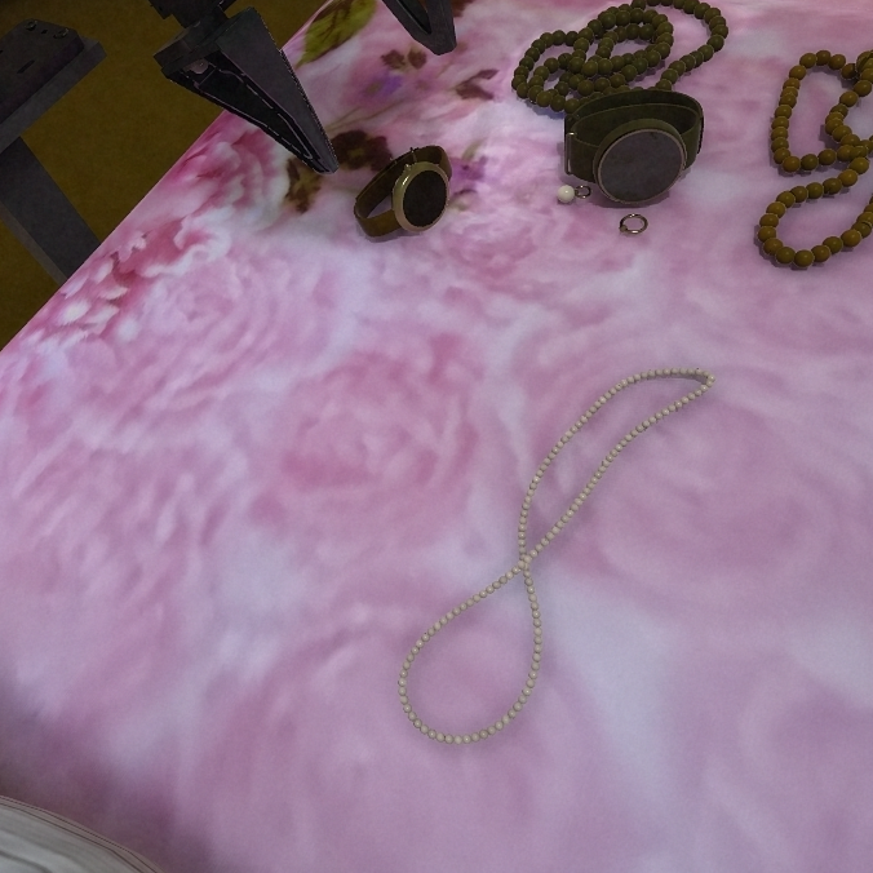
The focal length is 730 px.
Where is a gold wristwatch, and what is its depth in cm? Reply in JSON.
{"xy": [415, 172], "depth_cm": 35.8}
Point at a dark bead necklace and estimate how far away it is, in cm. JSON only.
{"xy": [632, 63], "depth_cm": 39.2}
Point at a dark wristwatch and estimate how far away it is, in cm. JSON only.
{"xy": [612, 156], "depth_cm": 33.5}
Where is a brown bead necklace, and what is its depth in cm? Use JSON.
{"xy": [784, 200], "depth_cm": 32.4}
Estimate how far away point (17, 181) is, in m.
0.544
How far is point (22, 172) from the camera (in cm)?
54.4
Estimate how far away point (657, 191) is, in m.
0.344
